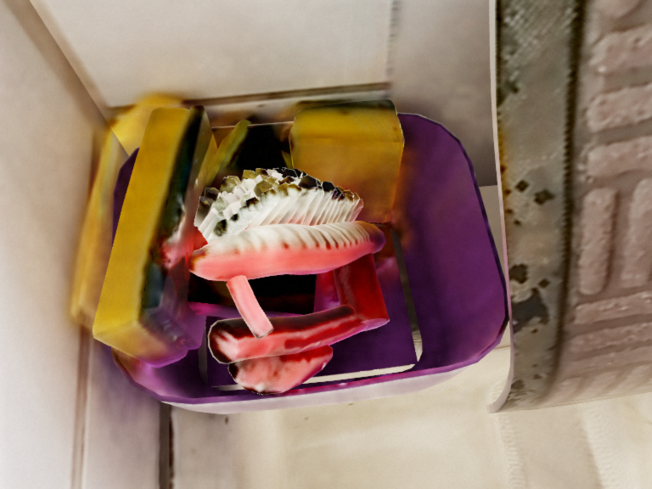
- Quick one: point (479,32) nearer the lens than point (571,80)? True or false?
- false
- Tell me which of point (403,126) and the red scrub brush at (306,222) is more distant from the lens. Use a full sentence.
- In terms of distance to the camera, between point (403,126) and the red scrub brush at (306,222) the larger belongs to point (403,126).
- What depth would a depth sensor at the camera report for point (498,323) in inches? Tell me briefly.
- From the lens, point (498,323) is about 8.4in away.
